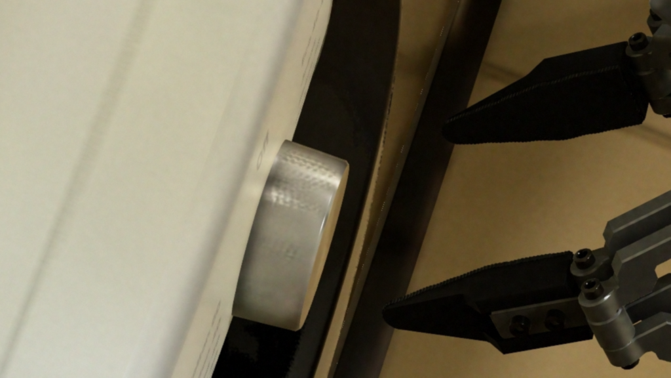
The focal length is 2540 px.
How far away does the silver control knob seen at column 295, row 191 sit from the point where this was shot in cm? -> about 72.2 centimetres
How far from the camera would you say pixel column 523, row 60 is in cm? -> about 163.1 centimetres
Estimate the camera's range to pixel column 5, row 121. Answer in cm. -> about 66.5 centimetres
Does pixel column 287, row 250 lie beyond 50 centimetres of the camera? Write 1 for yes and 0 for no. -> 1
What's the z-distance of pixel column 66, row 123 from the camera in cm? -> about 66.9 centimetres
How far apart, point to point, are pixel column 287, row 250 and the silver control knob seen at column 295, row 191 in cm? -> about 1.7 centimetres
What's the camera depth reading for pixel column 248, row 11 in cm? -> about 69.4 centimetres
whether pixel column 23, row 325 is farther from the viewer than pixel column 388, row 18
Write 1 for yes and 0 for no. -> 0
